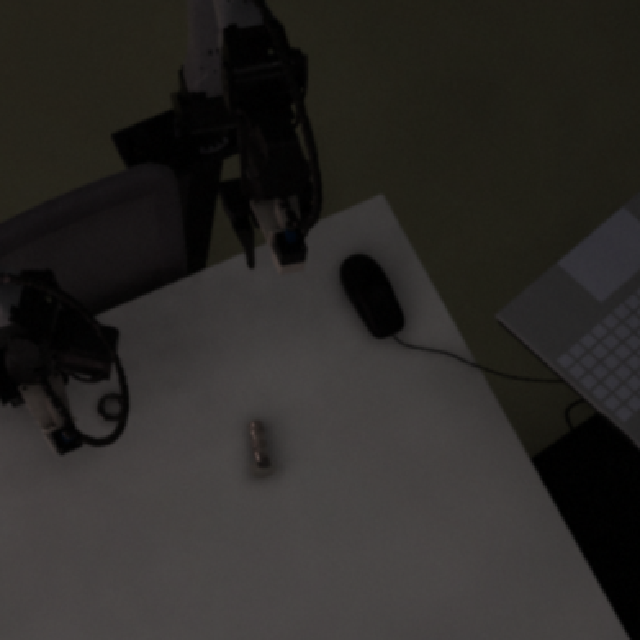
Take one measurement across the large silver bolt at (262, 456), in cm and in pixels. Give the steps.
Real size ≈ 6.9 cm
Opposite edges: (260, 420), (264, 477)
Apparent size = √((264 - 260)² + (477 - 420)²) = 57 px
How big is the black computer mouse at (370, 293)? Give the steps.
Real size ≈ 11.1 cm
Opposite edges: (351, 255), (391, 335)
Apparent size = √((391 - 351)² + (335 - 255)²) = 89 px
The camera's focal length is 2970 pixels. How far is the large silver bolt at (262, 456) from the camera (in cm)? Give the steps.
Distance from the camera = focal length · real size / apparent size = 2970 · 6.9 / 57 = 359.5 cm
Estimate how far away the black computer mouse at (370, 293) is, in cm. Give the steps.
Distance from the camera = focal length · real size / apparent size = 2970 · 11.1 / 89 = 370.4 cm
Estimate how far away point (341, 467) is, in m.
3.530
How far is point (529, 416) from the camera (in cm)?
435.1
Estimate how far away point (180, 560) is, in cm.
348.0
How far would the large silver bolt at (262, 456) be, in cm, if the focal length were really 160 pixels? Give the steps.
Distance from the camera = focal length · real size / apparent size = 160 · 6.9 / 57 = 19.4 cm
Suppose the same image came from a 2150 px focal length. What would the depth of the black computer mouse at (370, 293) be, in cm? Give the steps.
Distance from the camera = focal length · real size / apparent size = 2150 · 11.1 / 89 = 268.1 cm
